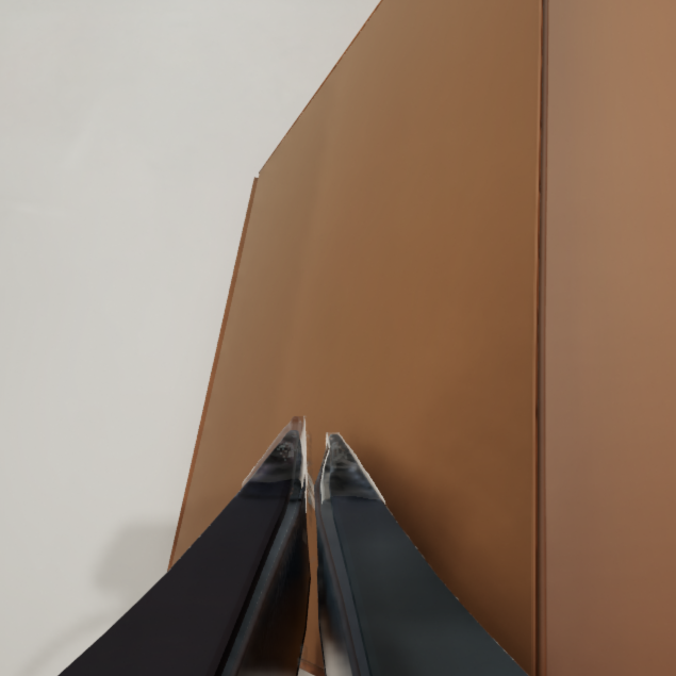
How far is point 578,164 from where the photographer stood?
89 mm

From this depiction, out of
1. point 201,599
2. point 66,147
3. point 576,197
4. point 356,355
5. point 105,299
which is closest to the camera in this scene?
point 201,599

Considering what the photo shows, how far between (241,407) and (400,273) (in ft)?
0.32

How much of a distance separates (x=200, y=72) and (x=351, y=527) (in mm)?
391

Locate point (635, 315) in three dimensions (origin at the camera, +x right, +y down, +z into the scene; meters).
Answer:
(0.040, -0.003, 0.077)

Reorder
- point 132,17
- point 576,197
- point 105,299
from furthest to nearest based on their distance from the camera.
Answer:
1. point 132,17
2. point 105,299
3. point 576,197

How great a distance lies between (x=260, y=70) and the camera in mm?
396

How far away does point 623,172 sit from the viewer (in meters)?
0.09

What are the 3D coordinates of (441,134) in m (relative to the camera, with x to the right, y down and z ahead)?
(0.022, -0.044, 0.125)

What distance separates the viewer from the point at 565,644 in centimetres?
6.6

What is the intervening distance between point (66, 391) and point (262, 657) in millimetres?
284

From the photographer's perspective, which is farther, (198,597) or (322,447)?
(322,447)

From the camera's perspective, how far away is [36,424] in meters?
0.31

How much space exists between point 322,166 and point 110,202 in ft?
0.69

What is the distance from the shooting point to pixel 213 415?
22.8 cm

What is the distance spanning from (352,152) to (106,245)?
225mm

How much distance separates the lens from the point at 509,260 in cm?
9.1

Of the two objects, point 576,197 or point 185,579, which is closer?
point 185,579

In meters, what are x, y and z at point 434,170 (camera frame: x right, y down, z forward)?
(0.021, -0.035, 0.122)

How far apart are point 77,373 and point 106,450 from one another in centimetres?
4.8

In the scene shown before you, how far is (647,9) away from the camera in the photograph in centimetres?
9.5

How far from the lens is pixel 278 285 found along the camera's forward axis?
0.658ft
